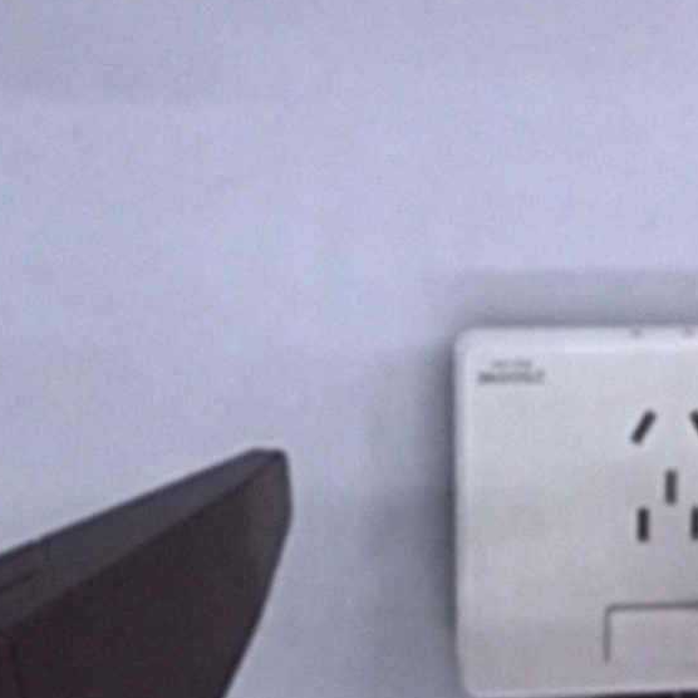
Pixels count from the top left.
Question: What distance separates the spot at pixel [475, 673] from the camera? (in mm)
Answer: 203 mm

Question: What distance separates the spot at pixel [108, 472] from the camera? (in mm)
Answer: 233 mm

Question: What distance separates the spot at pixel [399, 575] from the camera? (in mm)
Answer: 228 mm

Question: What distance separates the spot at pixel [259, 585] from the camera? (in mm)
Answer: 107 mm

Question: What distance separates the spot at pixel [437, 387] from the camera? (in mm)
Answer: 221 mm

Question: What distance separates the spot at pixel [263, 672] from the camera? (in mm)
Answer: 236 mm

